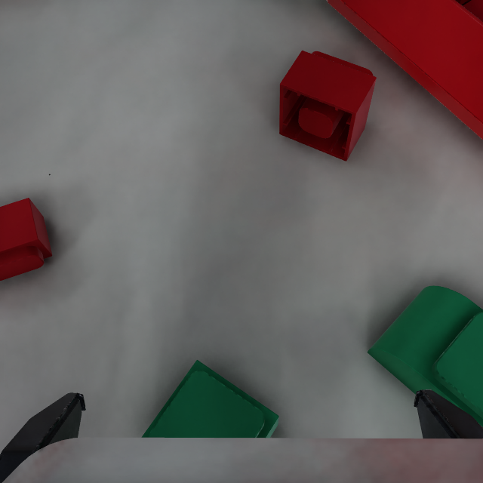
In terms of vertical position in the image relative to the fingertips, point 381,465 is further down.
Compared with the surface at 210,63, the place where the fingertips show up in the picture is lower.
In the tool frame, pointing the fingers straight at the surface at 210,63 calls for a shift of 15 millimeters to the left and 51 millimeters up.
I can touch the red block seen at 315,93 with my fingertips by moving 26 millimeters to the right, 52 millimeters up and 102 millimeters forward.
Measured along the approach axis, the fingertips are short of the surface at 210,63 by 158 millimeters.
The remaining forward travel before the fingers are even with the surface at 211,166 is 112 millimeters.
